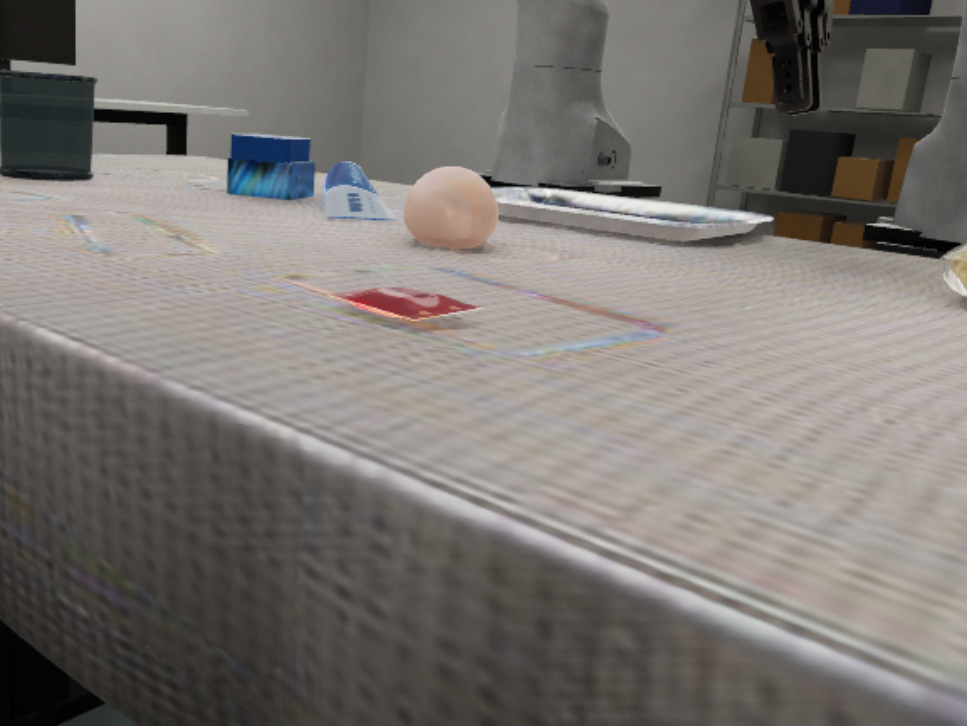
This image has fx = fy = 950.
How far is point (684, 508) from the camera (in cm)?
22.0
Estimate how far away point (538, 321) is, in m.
0.41
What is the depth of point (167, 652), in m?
0.32
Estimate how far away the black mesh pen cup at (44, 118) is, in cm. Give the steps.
Actual span ≈ 9.1 cm
Edges: (42, 179), (46, 74)
Span in pixels = √((46 − 42)² + (179 − 74)²) = 105 px
Distance = focal length × actual span ÷ span in pixels = 950 × 9.1 ÷ 105 = 82.3 cm
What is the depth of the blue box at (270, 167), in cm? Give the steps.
Actual span ≈ 8.2 cm
Edges: (227, 167), (315, 167)
Span in pixels = 315 − 227 = 88 px
Distance = focal length × actual span ÷ span in pixels = 950 × 8.2 ÷ 88 = 88.5 cm
